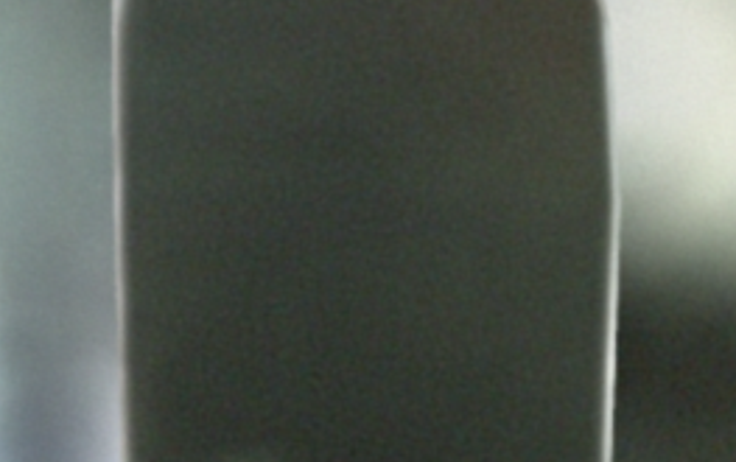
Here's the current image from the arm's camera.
Operator: Could you estimate how far the point at <160, 43> is from the camera? Report lengths in mm. Answer in JSON.
Robot: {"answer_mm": 55}
Operator: So how far away from us is the point at <208, 113> in this picture? Report lengths in mm. Answer in JSON.
Robot: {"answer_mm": 55}
Operator: What's the depth of the point at <443, 233> in this frame? Report lengths in mm. Answer in JSON.
Robot: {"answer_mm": 55}
Operator: Can you measure the point at <443, 233> to the point at <664, 362>? Report lengths in mm. Answer in JSON.
Robot: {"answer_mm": 46}
Operator: Could you check which is nearer to the camera, the point at <535, 194> or the point at <703, 172>? Answer in JSON.
Robot: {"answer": "point at <535, 194>"}
Operator: What is the depth value of the point at <734, 71>? Report lengths in mm. Answer in JSON.
Robot: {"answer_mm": 92}
Operator: depth of the point at <664, 362>
Report lengths in mm. Answer in JSON.
Robot: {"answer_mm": 97}
